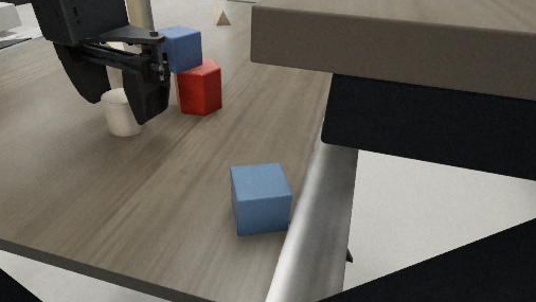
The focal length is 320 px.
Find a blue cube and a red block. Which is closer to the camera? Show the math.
Blue cube: pixel (261, 192), depth ≈ 16.9 cm
Red block: pixel (202, 83), depth ≈ 26.8 cm
Depths: 16.9 < 26.8
Closer to the camera: blue cube
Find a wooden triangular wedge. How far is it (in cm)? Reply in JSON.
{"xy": [221, 18], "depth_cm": 51.8}
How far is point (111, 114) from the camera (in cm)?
24.5
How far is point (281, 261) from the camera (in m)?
0.162
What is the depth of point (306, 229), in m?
0.179
